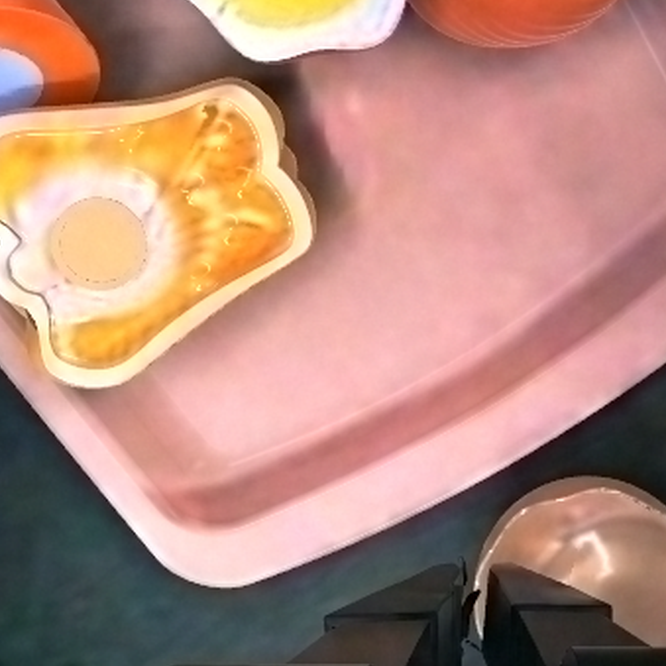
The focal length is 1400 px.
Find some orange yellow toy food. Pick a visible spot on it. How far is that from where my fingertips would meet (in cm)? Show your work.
Where the fingertips would meet: at (480, 616), depth ≈ 19.1 cm
Orange yellow toy food: at (103, 224), depth ≈ 23.9 cm
Ahead = object depth - fingertip depth = 23.9 - 19.1 = 4.8 cm
Right of the fingertips ≈ -6.3 cm
Down from the fingertips ≈ -6.0 cm
Total distance = √(ahead² + right² + down²) = √(4.8² + (-6.3)² + (-6.0)²) = 9.9 cm
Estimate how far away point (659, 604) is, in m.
0.276
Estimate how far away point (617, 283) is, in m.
0.261
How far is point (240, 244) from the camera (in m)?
0.246
